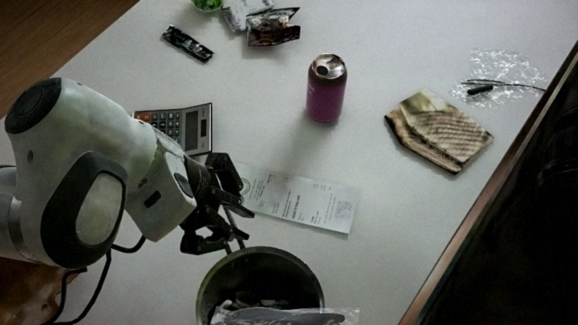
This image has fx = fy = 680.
Find the depth of the till receipt at (288,193).
A. 15.1 inches
B. 25.9 inches
C. 44.4 inches
C.

Along the viewing direction, how far away is the dark wrapper at (263,25)?
A. 51.4 inches
B. 103.6 inches
C. 25.5 inches
D. 12.7 inches
A.

What's the distance from my viewpoint to the surface at (127,27)?
A. 52.1 inches
B. 82.2 inches
A.

What's the range from the camera to the surface at (53,91)?
A. 53.3 inches
B. 25.0 inches
B.

